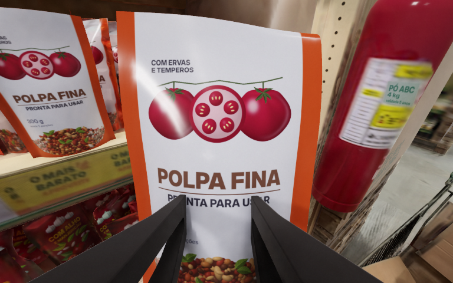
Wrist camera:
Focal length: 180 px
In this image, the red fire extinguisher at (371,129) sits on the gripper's right.
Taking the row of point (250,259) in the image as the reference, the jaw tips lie above it.
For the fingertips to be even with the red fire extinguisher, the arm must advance 0.24 m.
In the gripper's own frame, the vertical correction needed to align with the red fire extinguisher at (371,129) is 0.04 m down.
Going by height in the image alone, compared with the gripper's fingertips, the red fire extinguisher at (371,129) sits higher.
